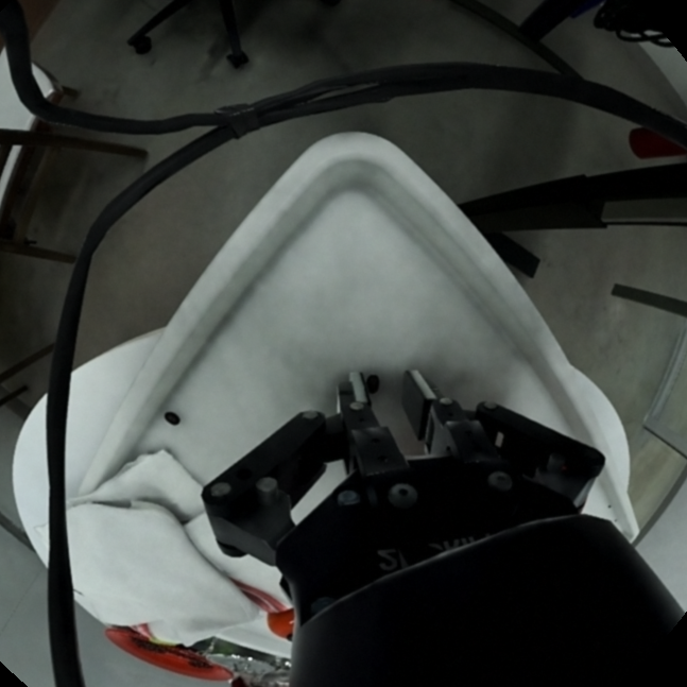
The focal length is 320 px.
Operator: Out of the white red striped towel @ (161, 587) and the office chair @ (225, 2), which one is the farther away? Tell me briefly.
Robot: the office chair
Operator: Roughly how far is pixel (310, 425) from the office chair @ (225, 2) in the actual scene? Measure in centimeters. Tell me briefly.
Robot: About 111.2 cm, straight-line.
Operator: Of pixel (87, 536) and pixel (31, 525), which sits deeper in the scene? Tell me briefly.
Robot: It's pixel (31, 525).
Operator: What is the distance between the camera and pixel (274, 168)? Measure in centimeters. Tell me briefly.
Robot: 77.1 cm.
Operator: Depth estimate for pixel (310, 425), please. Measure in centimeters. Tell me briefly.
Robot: Its depth is about 11.1 cm.
